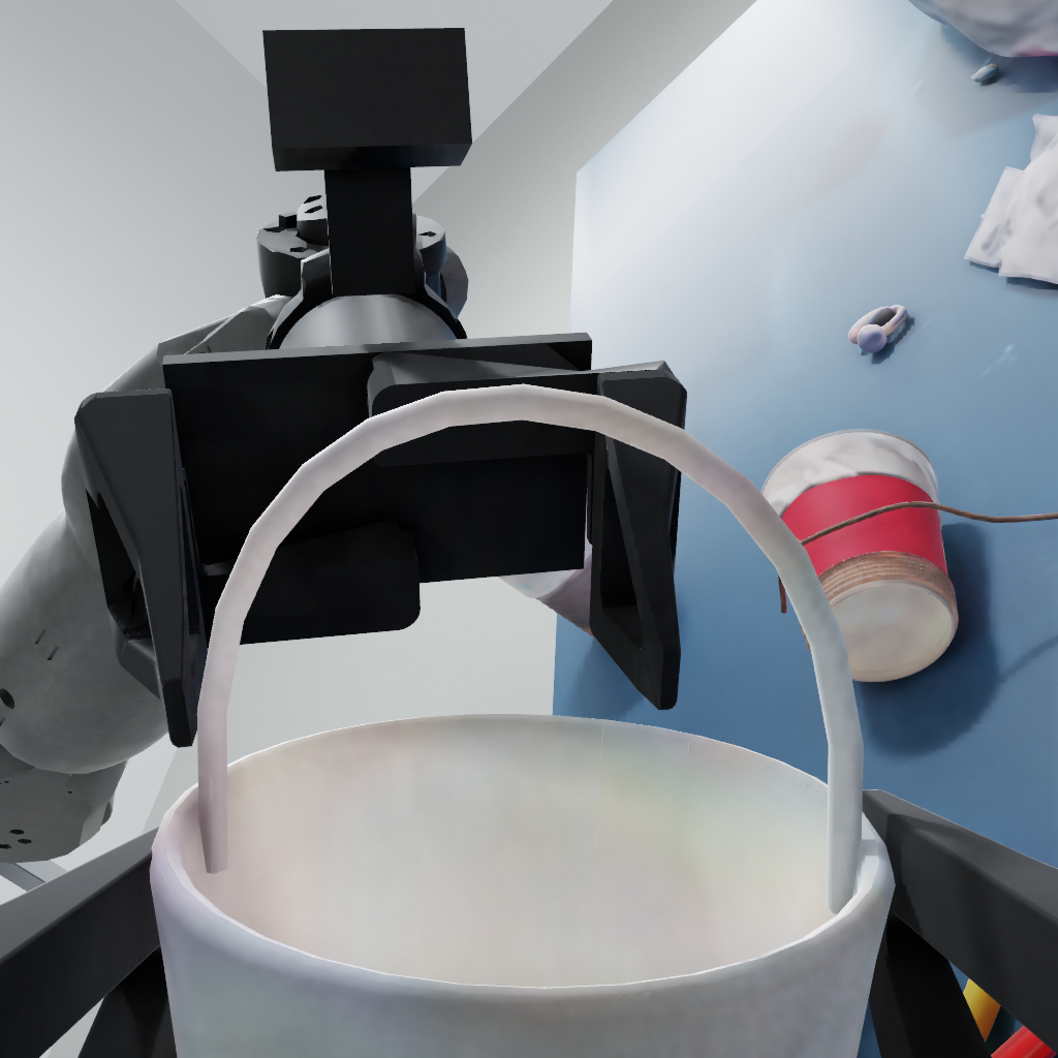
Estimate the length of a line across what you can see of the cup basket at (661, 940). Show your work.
Physical span ≈ 6.7 cm
Edges: (197, 721), (859, 721)
Apparent span = 859 - 197 = 662 px
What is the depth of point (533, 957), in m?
0.165
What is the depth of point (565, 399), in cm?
11.7
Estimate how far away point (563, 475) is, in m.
0.320
